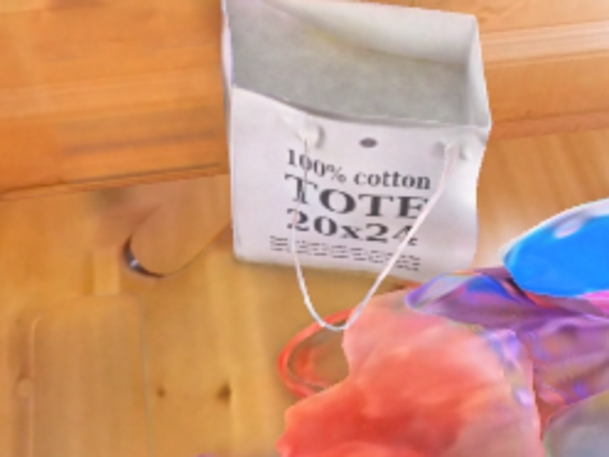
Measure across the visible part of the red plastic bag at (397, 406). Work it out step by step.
Physical size ≈ 19.3 cm
Edge pixels: (290, 406), (537, 406)
Apparent size = 537 - 290 = 247 px
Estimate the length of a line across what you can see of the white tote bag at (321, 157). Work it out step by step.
Physical size ≈ 20.3 cm
Edge pixels: (228, 157), (483, 157)
Apparent size = 483 - 228 = 255 px
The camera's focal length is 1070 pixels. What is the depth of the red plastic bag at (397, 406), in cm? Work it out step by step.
Distance = focal length × physical size / apparent size = 1070 × 19.3 / 247 = 83.6 cm
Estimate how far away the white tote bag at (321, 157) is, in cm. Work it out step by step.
Distance = focal length × physical size / apparent size = 1070 × 20.3 / 255 = 85.2 cm
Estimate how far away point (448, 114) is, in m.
0.933
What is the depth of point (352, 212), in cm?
86.5
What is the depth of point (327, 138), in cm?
79.0
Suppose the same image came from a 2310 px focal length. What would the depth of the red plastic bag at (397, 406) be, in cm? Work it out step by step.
Distance = focal length × physical size / apparent size = 2310 × 19.3 / 247 = 180.5 cm
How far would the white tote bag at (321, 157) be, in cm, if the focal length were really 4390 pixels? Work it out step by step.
Distance = focal length × physical size / apparent size = 4390 × 20.3 / 255 = 349.5 cm
